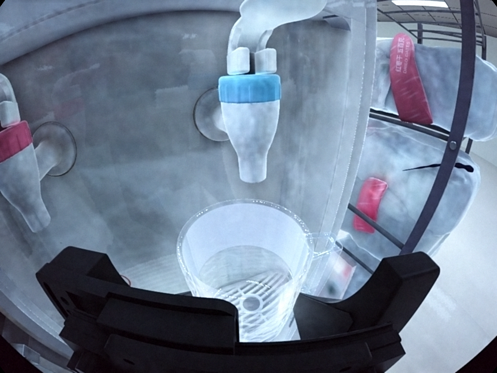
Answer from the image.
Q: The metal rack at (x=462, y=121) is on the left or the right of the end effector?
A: Right.
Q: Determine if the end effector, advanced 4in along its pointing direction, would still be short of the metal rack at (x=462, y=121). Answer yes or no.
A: No.
